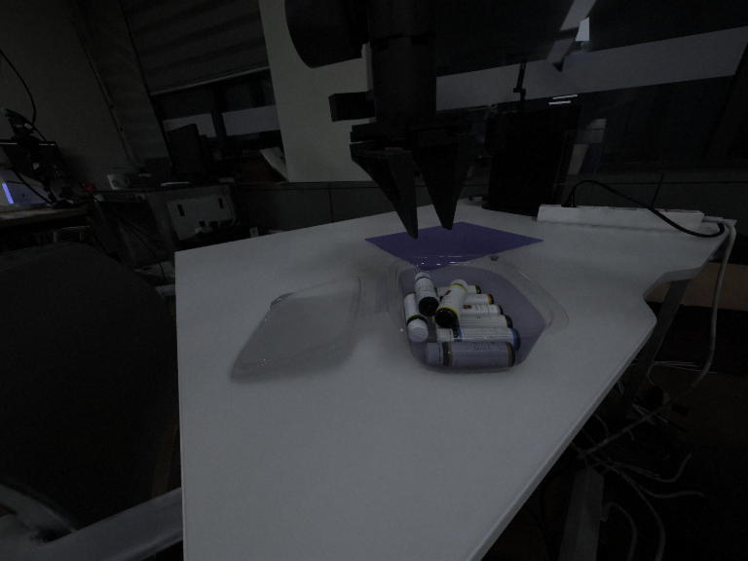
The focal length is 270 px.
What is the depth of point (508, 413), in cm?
21.2
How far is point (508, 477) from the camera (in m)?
0.170
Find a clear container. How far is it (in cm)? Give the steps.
Location: (321, 308)
Edge pixels: (260, 319), (564, 310)
Size in the image = sqrt((564 - 260)^2 + (319 - 310)^2) = 304 px
Actual size: about 32.5 cm
Depth = focal length * actual size / size in the image = 270 * 32.5 / 304 = 28.9 cm
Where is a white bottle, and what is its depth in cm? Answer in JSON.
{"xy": [424, 293], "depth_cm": 30.7}
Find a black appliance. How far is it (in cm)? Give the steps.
Location: (524, 151)
Edge pixels: (483, 146), (558, 162)
Size in the image = sqrt((558 - 483)^2 + (162 - 146)^2) = 77 px
Actual size: about 25.5 cm
Depth = focal length * actual size / size in the image = 270 * 25.5 / 77 = 89.4 cm
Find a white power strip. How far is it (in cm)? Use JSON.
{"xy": [599, 213], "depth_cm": 69.2}
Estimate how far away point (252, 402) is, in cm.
23.4
